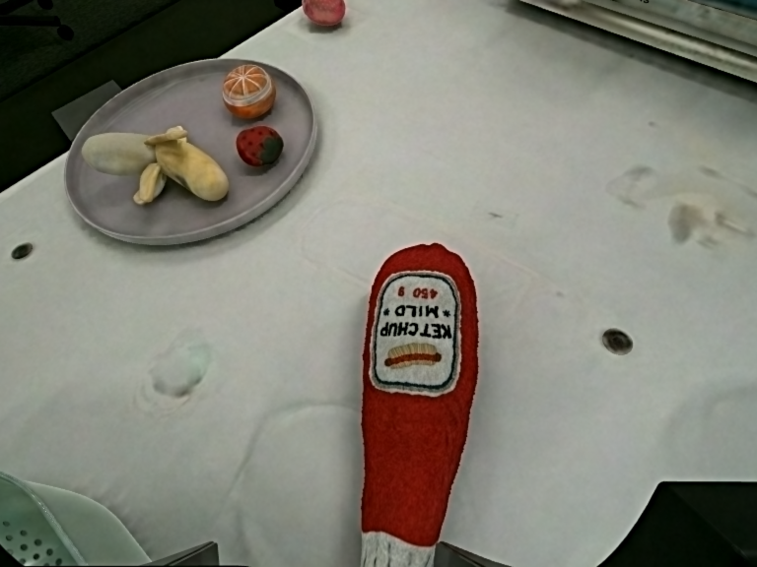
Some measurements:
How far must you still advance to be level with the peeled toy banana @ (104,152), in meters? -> ~0.279 meters
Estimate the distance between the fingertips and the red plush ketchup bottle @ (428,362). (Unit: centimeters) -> ~11.5 centimeters
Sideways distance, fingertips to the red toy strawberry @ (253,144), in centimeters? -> 7.9 centimeters to the left
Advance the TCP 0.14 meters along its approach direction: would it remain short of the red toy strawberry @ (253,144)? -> Yes
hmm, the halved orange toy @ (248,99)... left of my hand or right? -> Left
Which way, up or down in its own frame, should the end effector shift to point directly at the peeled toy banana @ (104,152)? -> Up
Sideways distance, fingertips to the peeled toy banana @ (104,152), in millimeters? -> 205 millimeters to the left
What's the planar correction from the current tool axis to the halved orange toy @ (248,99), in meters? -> 0.092 meters to the left, 0.191 meters up
